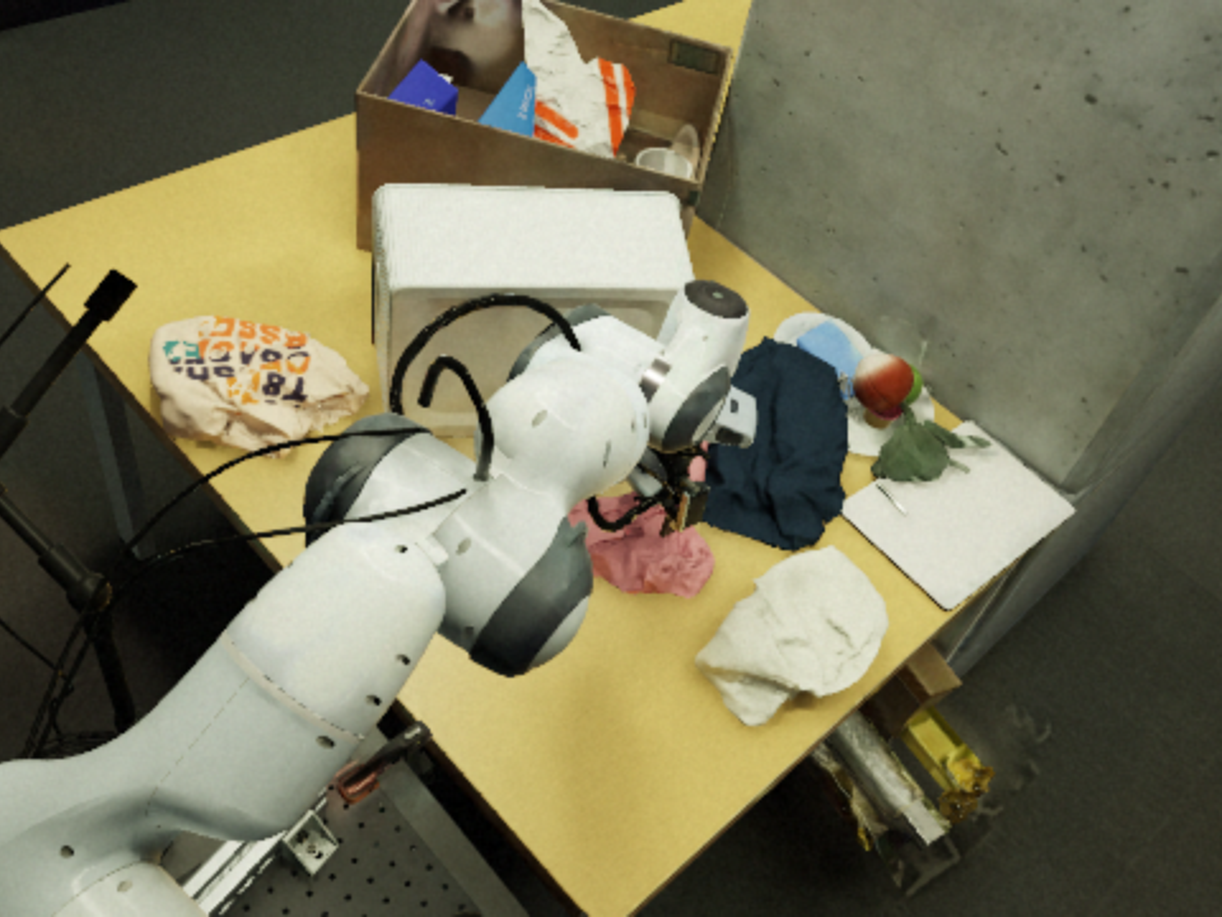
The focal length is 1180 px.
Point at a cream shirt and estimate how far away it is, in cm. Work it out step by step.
Pixel: (291, 398)
Endpoints: (148, 366), (358, 408)
Size in the image = sqrt((358 - 148)^2 + (408 - 366)^2) = 214 px
Real size: about 25.7 cm
Distance from the camera = focal length * real size / size in the image = 1180 * 25.7 / 214 = 141.7 cm
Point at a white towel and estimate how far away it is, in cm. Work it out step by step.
Pixel: (800, 599)
Endpoints: (753, 584), (834, 692)
Size in the image = sqrt((834 - 753)^2 + (692 - 584)^2) = 135 px
Real size: about 15.4 cm
Distance from the camera = focal length * real size / size in the image = 1180 * 15.4 / 135 = 134.6 cm
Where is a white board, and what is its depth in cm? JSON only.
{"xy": [1001, 520], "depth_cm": 160.8}
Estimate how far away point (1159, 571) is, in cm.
262.2
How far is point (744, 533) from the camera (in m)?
1.510
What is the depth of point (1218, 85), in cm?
127.3
